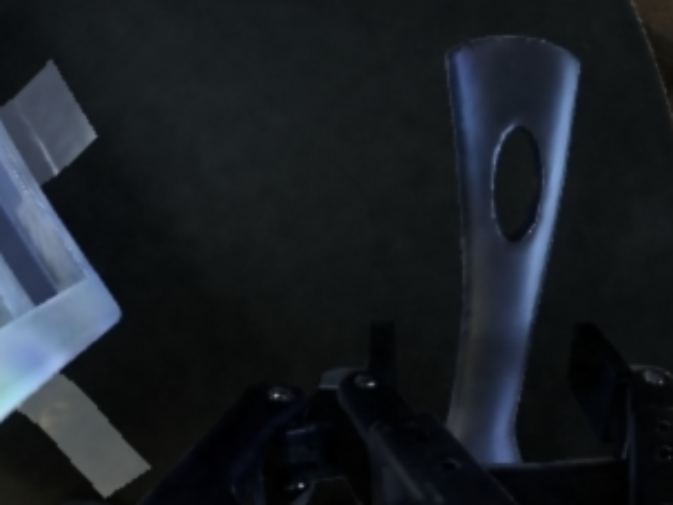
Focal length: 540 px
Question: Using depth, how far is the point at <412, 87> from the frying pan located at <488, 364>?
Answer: 4.8 in

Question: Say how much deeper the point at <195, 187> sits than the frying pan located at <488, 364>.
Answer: 3.5 in

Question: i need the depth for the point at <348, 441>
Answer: 4.4 in

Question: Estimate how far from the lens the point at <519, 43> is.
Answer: 4.6 in

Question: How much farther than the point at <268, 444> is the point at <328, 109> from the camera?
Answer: 4.8 in

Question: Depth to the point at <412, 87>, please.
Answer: 8.4 in

